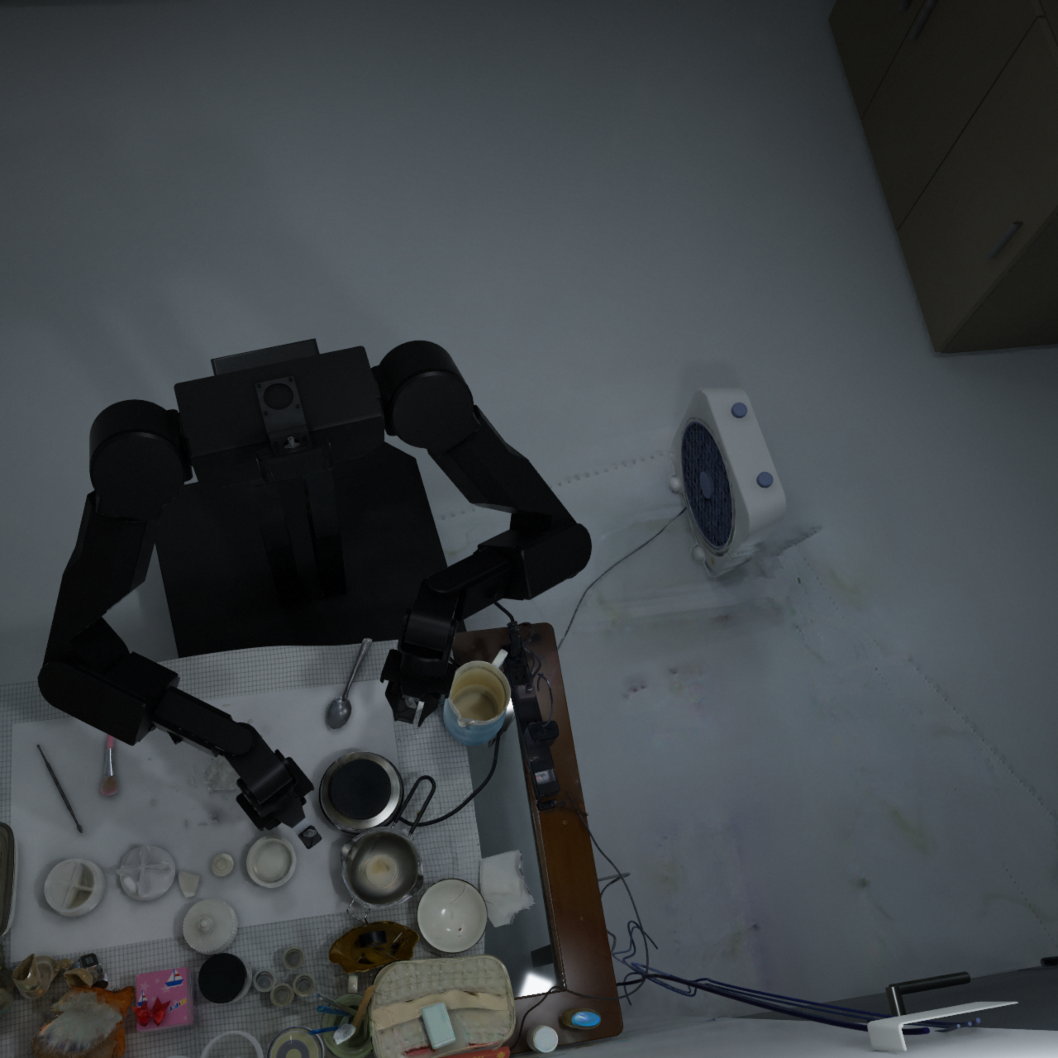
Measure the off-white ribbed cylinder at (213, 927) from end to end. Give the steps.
Real size ≈ 8.4 cm
Edges: (186, 914), (233, 938)
Apparent size = √((233 - 186)² + (938 - 914)²) = 53 px
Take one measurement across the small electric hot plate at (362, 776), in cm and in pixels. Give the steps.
Real size ≈ 13.7 cm
Edges: (319, 804), (402, 779)
Apparent size = √((402 - 319)² + (804 - 779)²) = 87 px
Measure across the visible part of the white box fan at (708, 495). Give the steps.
Real size ≈ 30.9 cm
Edges: (693, 422), (720, 547)
Apparent size = √((720 - 693)² + (547 - 422)²) = 128 px
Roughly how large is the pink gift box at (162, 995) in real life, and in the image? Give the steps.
Real size ≈ 8.7 cm
Edges: (159, 971), (168, 1029)
Apparent size = √((168 - 159)² + (1029 - 971)²) = 59 px
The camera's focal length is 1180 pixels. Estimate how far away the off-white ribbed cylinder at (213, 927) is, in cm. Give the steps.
Depth = focal length × real size / apparent size = 1180 × 8.4 / 53 = 187.0 cm
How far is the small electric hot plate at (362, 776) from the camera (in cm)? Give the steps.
Depth = focal length × real size / apparent size = 1180 × 13.7 / 87 = 185.8 cm
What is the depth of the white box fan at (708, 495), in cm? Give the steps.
Depth = focal length × real size / apparent size = 1180 × 30.9 / 128 = 284.9 cm
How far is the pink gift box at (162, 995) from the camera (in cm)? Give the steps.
Depth = focal length × real size / apparent size = 1180 × 8.7 / 59 = 174.0 cm
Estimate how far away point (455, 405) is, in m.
1.63
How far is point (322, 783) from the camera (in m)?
1.90
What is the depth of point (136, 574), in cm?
164.6
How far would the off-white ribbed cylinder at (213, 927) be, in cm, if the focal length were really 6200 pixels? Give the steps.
Depth = focal length × real size / apparent size = 6200 × 8.4 / 53 = 982.6 cm
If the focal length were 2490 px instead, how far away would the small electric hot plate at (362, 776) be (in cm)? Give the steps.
Depth = focal length × real size / apparent size = 2490 × 13.7 / 87 = 392.1 cm
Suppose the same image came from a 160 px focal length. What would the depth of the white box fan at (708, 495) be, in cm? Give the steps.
Depth = focal length × real size / apparent size = 160 × 30.9 / 128 = 38.6 cm
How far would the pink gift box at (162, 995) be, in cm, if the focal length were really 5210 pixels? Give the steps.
Depth = focal length × real size / apparent size = 5210 × 8.7 / 59 = 768.3 cm
